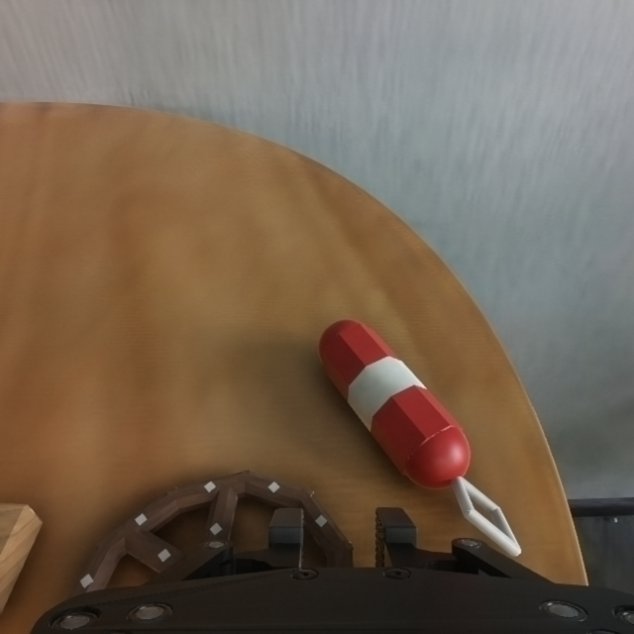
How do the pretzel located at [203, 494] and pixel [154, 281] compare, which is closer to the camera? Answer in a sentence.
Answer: In the comparison between the pretzel located at [203, 494] and pixel [154, 281], the closer to the camera is the pretzel located at [203, 494].
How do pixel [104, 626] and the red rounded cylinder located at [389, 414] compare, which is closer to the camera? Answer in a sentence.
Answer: In the comparison between pixel [104, 626] and the red rounded cylinder located at [389, 414], the closer to the camera is pixel [104, 626].
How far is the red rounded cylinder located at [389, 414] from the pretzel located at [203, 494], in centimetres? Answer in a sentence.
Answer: The distance separating the red rounded cylinder located at [389, 414] and the pretzel located at [203, 494] is roughly 6.2cm.
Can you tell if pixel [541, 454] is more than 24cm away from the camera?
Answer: Nope
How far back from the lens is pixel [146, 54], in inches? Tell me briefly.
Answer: In camera coordinates, pixel [146, 54] has a depth of 14.5in.
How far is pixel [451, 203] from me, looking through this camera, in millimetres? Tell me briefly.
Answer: Along the camera's viewing axis, pixel [451, 203] is 465mm out.
